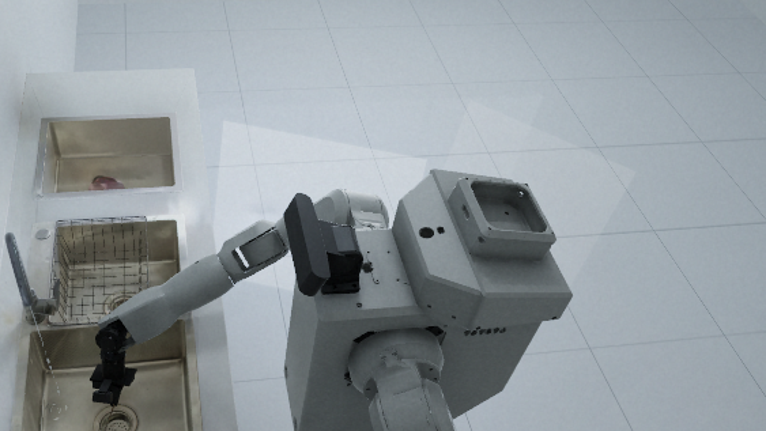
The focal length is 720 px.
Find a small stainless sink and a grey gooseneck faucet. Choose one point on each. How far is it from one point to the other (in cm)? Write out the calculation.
Small stainless sink: at (80, 159), depth: about 245.6 cm
Grey gooseneck faucet: at (30, 299), depth: about 150.6 cm
Gap across the image: about 45.7 cm
Depth gap = 245.6 - 150.6 = 95.0 cm
Distance = sqrt(gap across the image^2 + depth gap^2) = sqrt(45.7^2 + 95.0^2) = 105.4 cm
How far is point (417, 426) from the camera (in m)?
1.052
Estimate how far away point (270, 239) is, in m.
1.715
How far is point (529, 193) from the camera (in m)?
1.127
